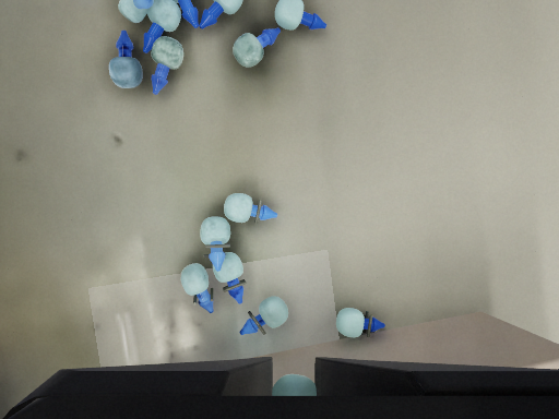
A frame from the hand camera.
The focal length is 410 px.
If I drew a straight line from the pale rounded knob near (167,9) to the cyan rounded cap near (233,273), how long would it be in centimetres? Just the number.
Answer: 11.1
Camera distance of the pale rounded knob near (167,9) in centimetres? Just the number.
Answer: 16.6
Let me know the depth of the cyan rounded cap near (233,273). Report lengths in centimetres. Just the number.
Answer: 17.4
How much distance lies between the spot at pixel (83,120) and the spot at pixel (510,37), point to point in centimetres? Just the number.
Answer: 20.4
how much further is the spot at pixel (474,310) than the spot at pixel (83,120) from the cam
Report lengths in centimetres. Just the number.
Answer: 3.2
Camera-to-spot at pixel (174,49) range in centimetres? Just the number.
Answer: 16.7
